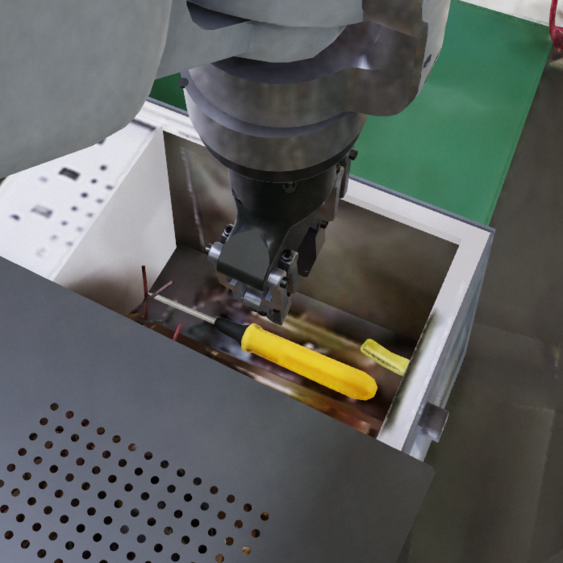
<question>whether pixel (x=10, y=198) is farther from the viewer than the yellow screwdriver seen at (x=330, y=373)
Write 1 for yes and 0 for no.</question>
<answer>0</answer>
<question>whether the dark grey panel seen at (x=350, y=523) is farther from the viewer than pixel (x=277, y=168)
Write 1 for yes and 0 for no.</question>
<answer>1</answer>
<question>whether pixel (x=210, y=455) is farther from the viewer than pixel (x=442, y=211)
Write 1 for yes and 0 for no.</question>
<answer>0</answer>
<question>From where this photo was taken, how far away is pixel (x=223, y=206)?</question>
<answer>637 millimeters</answer>
<question>Depth reading at pixel (x=159, y=112)?</question>
<answer>577 millimeters</answer>
<question>Depth of pixel (x=223, y=182) from the viewer?</question>
<answer>614 millimeters</answer>
<question>Please give distance of the dark grey panel seen at (x=350, y=523) from pixel (x=223, y=182).</question>
<answer>249 millimeters</answer>
